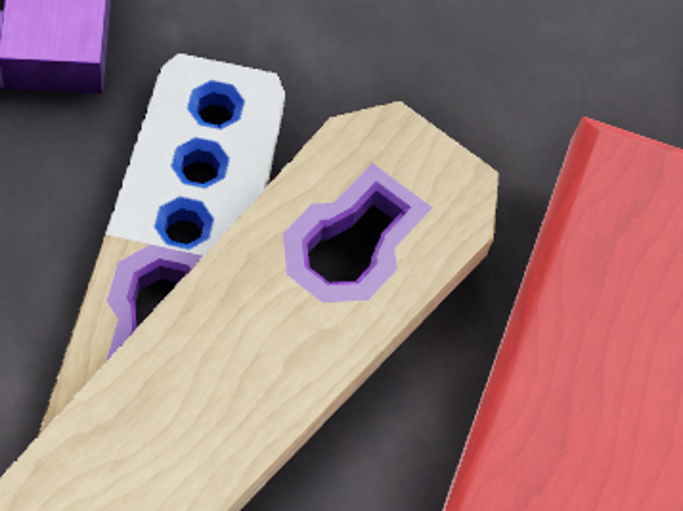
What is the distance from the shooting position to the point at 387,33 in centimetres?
38.9

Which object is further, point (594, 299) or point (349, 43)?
point (349, 43)

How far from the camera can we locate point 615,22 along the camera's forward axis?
39.7cm

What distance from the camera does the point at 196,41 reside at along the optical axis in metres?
0.383

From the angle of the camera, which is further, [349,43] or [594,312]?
[349,43]

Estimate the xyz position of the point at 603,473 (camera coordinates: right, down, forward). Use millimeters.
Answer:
(52, 44, 319)

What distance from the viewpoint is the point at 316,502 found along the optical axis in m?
0.333

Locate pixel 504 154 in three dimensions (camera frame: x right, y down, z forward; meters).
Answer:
(0.038, -0.024, 0.377)

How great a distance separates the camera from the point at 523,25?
1.292 ft

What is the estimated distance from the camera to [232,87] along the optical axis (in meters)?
0.367

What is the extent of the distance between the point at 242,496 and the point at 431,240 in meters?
0.072

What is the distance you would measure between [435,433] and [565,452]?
3.4 cm

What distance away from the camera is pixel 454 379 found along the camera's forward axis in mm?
349

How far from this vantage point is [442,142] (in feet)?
1.164

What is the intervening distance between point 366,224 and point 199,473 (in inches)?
3.14

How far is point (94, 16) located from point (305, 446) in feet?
0.373
